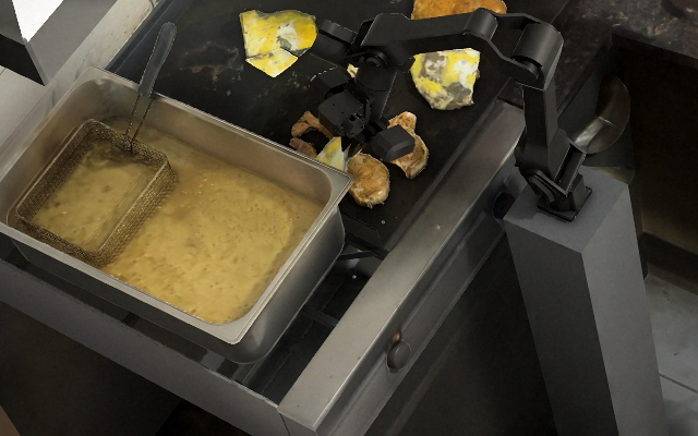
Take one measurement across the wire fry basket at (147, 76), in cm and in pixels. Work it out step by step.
Physical size ≈ 17.3 cm
Edges: (89, 118), (171, 183)
Apparent size = √((171 - 89)² + (183 - 118)²) = 105 px
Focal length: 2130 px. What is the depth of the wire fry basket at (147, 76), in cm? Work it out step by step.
Distance from the camera = focal length · physical size / apparent size = 2130 · 17.3 / 105 = 350.9 cm
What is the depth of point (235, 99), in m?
3.493
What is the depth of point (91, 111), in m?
3.416
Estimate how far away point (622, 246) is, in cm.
333.4
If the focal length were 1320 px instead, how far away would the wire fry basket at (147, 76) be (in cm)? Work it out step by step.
Distance from the camera = focal length · physical size / apparent size = 1320 · 17.3 / 105 = 217.5 cm
